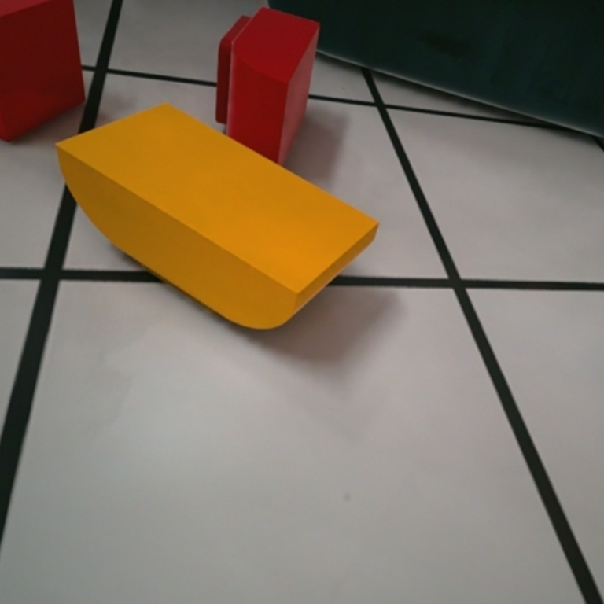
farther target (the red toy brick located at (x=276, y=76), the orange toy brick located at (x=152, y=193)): red toy brick
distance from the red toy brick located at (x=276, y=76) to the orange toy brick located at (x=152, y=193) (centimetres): 5.3
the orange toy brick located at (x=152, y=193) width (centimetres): 3.7
